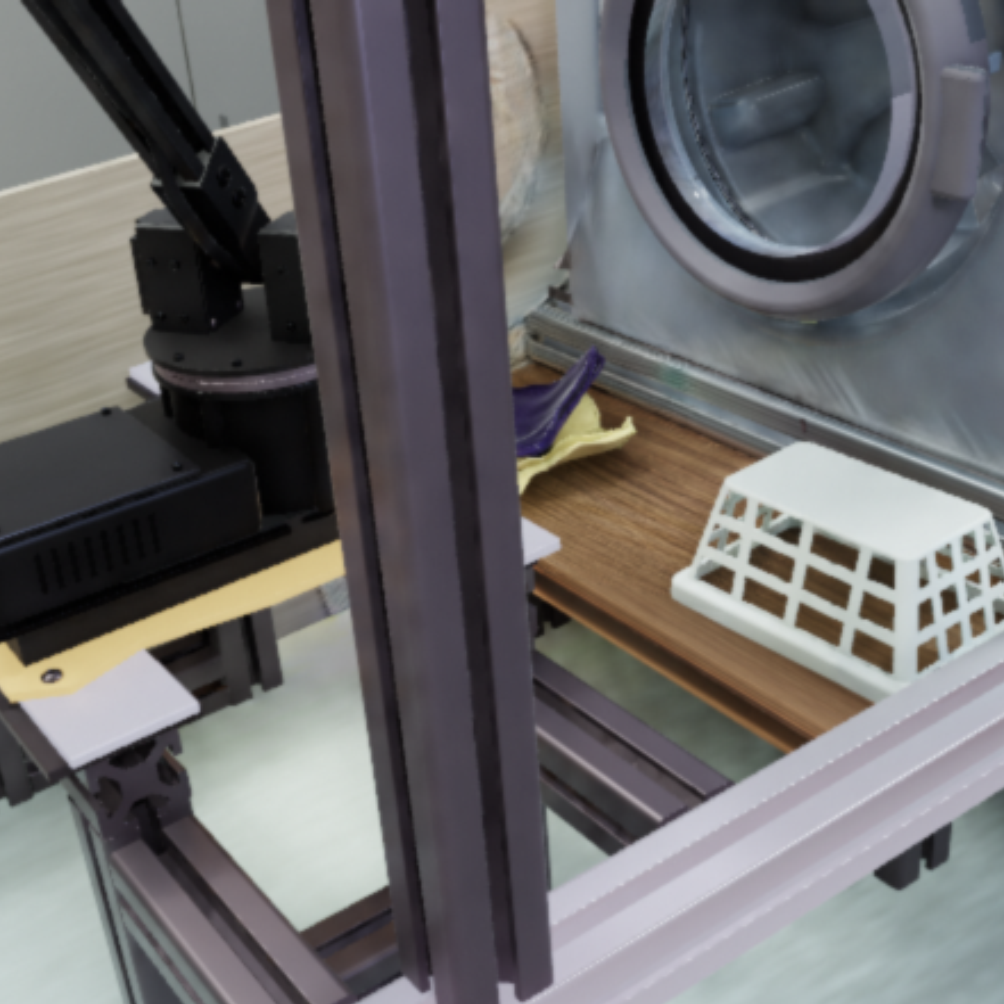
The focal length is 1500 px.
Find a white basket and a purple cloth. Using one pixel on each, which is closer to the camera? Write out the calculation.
White basket: pixel (845, 488), depth ≈ 70.5 cm
Purple cloth: pixel (533, 410), depth ≈ 92.7 cm
Compare the depths: 70.5 < 92.7
Closer: white basket
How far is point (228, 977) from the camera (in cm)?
52.5
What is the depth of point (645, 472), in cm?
87.9
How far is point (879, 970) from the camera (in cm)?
70.3
